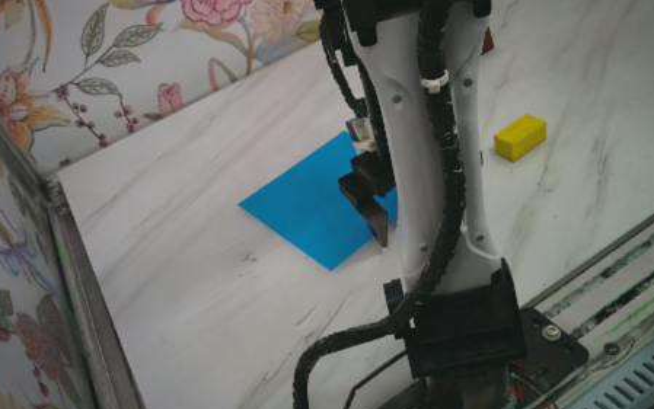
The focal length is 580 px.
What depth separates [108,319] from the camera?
743mm

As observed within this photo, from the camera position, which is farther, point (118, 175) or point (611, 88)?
point (118, 175)

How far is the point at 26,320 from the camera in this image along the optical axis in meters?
0.637

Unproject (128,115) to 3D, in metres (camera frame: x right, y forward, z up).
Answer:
(-0.357, 1.036, 0.160)

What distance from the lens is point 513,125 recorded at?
712 mm

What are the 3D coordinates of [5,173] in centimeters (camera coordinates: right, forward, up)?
(-51.5, 91.6, 4.9)

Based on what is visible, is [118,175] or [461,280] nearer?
[461,280]

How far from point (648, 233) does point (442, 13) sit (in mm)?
448

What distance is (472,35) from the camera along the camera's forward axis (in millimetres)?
261

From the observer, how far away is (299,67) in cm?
104.3

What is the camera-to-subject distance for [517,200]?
2.151 ft

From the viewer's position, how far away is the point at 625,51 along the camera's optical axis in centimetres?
82.8

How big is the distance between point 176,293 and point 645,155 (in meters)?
0.559

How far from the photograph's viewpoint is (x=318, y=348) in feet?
1.364

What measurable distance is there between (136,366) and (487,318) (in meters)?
0.387

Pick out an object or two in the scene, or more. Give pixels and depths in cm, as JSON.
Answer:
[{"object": "yellow box", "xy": [533, 130], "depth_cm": 69.7}]

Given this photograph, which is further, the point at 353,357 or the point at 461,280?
the point at 353,357

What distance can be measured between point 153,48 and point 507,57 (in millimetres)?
593
